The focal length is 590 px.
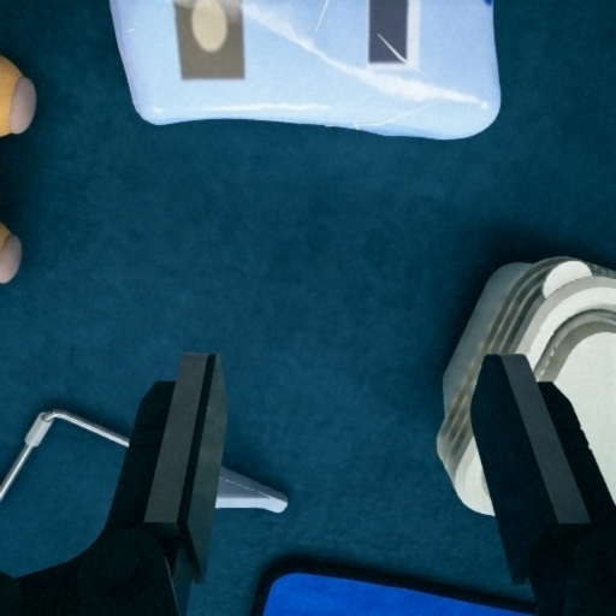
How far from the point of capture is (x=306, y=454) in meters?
0.341

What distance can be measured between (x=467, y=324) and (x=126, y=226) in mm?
181

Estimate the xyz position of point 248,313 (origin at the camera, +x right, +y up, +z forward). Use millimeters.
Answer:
(-31, -3, 302)

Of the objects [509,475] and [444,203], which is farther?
[444,203]

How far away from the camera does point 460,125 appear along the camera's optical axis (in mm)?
155

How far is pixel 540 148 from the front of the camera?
0.944 ft

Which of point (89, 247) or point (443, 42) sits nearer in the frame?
point (443, 42)

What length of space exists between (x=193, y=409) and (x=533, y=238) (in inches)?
9.85

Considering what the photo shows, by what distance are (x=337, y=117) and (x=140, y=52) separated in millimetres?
50

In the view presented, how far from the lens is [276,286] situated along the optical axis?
29.8 cm

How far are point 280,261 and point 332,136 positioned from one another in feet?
0.213

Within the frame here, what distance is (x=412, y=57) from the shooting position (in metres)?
0.146

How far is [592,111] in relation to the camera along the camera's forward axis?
284mm

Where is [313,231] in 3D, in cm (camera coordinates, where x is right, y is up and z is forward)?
(0.3, 3.8, 28.9)

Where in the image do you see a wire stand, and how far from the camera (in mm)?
(244, 489), 331 mm

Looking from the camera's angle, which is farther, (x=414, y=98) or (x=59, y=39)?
(x=59, y=39)

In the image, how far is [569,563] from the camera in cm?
8.7

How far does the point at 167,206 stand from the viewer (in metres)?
0.276
